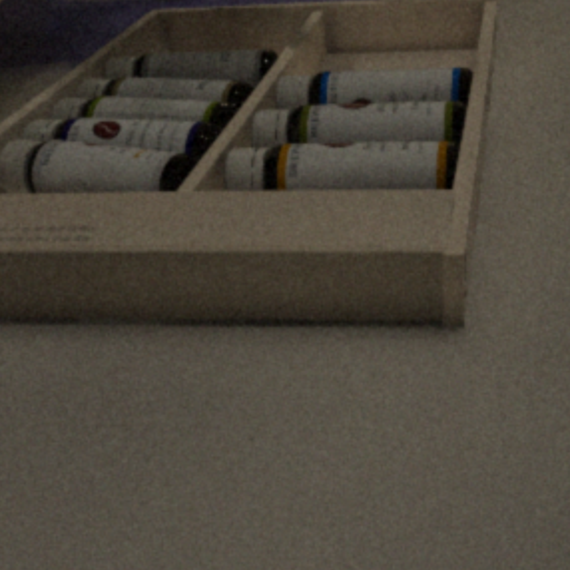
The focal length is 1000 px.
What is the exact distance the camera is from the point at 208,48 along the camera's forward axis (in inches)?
21.16

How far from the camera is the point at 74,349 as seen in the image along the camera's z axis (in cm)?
28.3

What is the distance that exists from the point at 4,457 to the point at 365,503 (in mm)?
89

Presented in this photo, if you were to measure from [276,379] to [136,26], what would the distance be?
0.302 metres

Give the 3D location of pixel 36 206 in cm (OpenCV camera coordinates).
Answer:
(-7.5, -2.4, 30.7)

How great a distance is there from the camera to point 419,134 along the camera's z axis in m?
0.355

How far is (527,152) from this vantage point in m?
0.382

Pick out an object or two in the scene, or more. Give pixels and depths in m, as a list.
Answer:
- wooden tray (373,246): 0.264 m

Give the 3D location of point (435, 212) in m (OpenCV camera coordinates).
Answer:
(0.042, -0.020, 0.276)

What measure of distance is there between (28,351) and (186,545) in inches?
3.95

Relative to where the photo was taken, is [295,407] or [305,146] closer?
[295,407]

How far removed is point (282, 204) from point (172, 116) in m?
0.113

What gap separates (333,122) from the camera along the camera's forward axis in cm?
36.3

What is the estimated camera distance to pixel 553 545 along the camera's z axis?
194 millimetres

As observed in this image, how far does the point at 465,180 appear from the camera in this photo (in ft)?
0.964

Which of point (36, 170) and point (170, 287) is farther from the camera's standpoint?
point (36, 170)

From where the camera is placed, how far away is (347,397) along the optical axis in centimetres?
24.8
